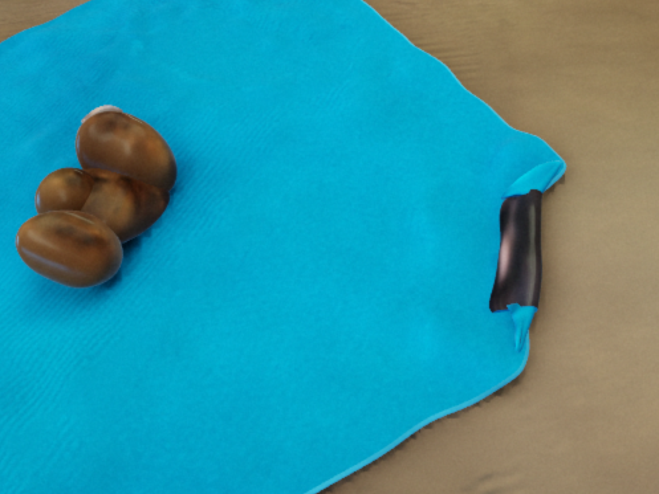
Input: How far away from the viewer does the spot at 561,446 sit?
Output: ~0.237 meters
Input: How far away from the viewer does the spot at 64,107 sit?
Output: ~0.375 meters
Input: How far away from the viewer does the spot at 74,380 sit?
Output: ~0.279 meters
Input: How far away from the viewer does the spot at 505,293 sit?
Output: ~0.267 meters
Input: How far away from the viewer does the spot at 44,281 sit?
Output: ~0.313 meters
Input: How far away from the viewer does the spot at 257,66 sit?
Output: ~0.370 meters
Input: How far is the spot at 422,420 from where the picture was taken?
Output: ~0.248 meters
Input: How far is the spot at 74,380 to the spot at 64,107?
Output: ~0.148 meters
